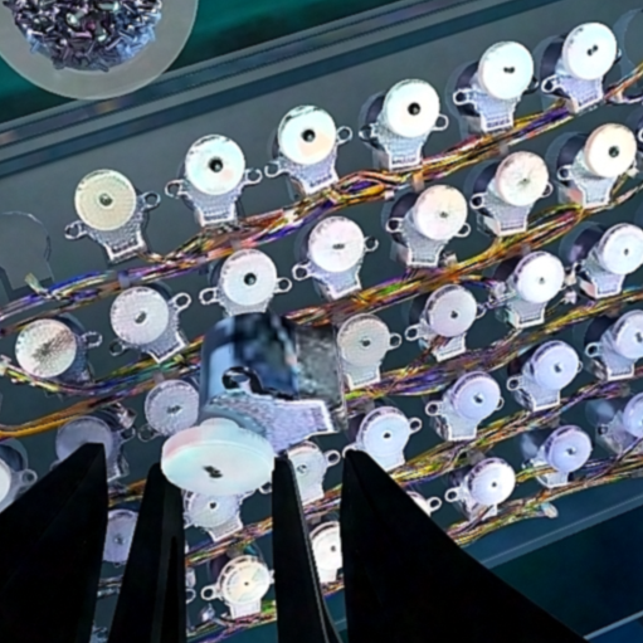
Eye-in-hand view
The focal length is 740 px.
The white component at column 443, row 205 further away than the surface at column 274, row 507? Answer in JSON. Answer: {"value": true}
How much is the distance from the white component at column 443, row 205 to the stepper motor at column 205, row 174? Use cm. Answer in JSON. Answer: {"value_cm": 9.7}
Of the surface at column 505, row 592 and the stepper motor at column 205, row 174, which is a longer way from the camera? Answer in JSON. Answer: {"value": "stepper motor at column 205, row 174"}
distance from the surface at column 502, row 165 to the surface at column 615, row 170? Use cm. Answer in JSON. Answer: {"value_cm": 5.1}
